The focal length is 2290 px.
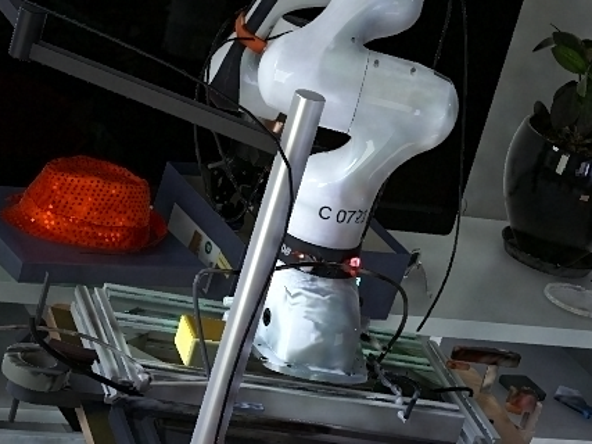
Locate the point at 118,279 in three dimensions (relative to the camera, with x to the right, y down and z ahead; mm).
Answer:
(-255, 83, 3290)

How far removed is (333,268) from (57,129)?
770 mm

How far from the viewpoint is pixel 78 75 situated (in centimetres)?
229.4

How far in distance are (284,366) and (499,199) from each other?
4.881 feet

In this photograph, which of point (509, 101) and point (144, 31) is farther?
point (509, 101)

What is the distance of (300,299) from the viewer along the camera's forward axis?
113.31 inches

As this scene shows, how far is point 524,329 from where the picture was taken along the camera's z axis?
12.201ft

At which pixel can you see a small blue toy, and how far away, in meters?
[573, 403], 3.993 meters

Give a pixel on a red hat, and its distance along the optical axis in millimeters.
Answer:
(61, 203), 3303 millimeters

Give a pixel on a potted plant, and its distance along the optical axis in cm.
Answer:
(546,193), 390.8 cm

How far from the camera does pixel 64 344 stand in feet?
9.339

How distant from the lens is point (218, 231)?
3.415m

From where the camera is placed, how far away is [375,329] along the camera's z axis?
310.5cm

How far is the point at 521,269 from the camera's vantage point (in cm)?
396.2

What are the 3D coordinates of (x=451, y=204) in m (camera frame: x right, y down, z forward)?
(0.263, -0.029, 3.883)

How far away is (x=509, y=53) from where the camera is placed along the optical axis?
413.1 cm

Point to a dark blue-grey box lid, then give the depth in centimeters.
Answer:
(171, 254), 337.6 centimeters

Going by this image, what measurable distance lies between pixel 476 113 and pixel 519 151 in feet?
0.514

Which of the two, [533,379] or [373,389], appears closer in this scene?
[373,389]

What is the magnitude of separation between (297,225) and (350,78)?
20.4 cm

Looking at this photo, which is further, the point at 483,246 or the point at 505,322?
the point at 483,246
